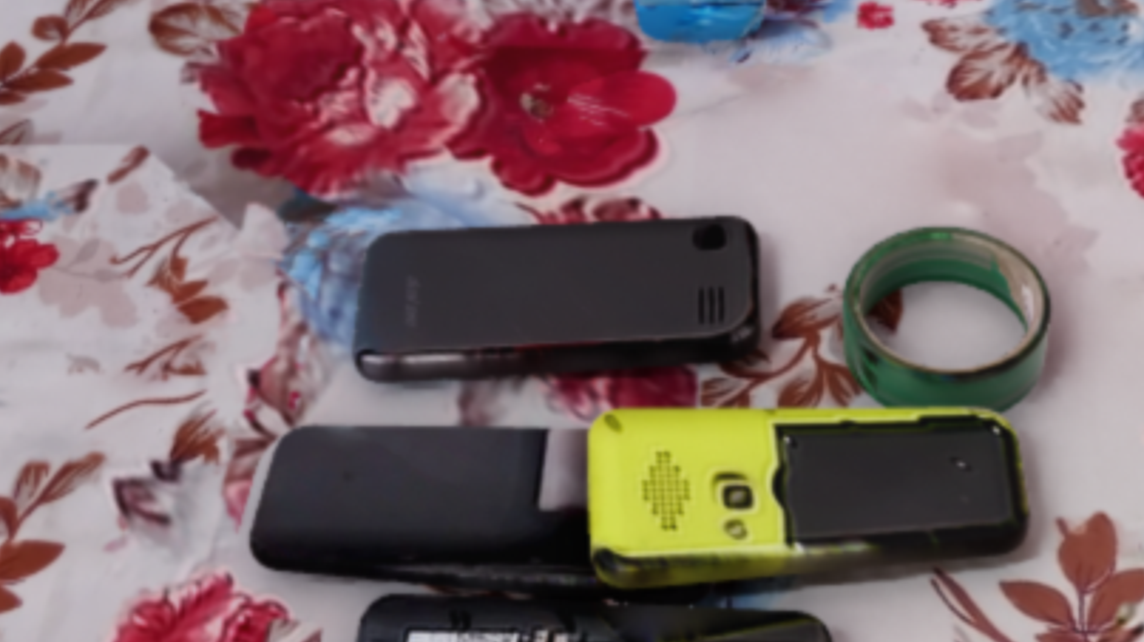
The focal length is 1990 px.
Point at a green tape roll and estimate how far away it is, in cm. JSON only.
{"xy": [1012, 373], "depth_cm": 48.8}
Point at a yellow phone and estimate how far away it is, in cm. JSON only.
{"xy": [770, 467], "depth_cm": 47.3}
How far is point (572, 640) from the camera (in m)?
0.45
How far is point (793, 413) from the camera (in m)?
0.48
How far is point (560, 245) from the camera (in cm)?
54.1
